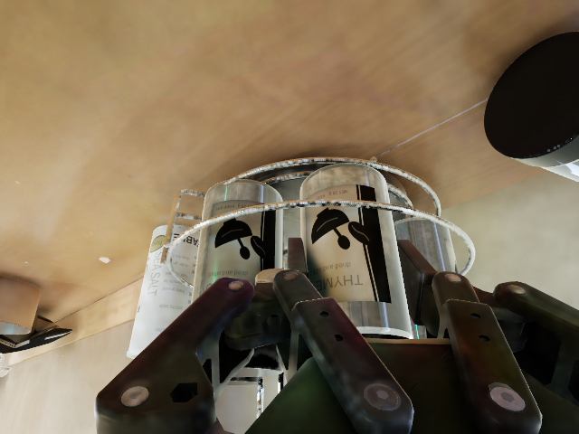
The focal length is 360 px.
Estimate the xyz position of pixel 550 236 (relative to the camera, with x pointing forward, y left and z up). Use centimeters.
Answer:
(22.7, -16.3, -1.2)

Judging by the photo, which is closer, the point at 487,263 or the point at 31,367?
the point at 487,263

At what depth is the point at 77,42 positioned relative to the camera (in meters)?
0.136

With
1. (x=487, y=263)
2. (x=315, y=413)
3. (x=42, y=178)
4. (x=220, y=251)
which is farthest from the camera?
(x=487, y=263)

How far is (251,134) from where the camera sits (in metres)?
0.180

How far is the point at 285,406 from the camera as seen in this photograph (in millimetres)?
75

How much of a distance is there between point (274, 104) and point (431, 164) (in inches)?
3.75

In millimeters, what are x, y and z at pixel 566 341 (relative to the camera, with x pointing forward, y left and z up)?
(101, -77, -34)

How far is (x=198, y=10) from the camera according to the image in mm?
125

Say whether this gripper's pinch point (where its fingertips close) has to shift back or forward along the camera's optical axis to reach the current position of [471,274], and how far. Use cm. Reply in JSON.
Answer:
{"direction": "forward", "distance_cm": 8.3}

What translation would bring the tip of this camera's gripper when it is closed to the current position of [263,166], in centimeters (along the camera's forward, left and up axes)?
(0.7, 3.9, 4.3)

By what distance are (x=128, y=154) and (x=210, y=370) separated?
13.8cm

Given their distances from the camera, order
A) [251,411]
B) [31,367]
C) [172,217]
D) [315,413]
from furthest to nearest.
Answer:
1. [31,367]
2. [251,411]
3. [172,217]
4. [315,413]

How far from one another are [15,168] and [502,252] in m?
0.305

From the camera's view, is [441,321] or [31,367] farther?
[31,367]

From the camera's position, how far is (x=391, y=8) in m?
0.123

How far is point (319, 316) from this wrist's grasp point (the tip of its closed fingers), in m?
0.081

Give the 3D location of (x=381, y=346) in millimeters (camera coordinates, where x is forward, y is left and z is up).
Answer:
(94, -24, -34)

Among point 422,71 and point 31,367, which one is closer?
point 422,71

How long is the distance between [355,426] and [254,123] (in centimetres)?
13.8

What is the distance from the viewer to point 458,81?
0.150 meters

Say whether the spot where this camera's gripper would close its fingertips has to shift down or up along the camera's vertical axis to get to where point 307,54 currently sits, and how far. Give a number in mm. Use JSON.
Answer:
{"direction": "up", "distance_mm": 81}

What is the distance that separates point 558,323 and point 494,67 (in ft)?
0.324

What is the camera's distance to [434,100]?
0.160 m

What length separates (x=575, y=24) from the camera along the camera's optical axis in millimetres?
128

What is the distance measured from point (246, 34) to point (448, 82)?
0.084 m

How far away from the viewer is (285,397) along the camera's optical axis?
0.078 m
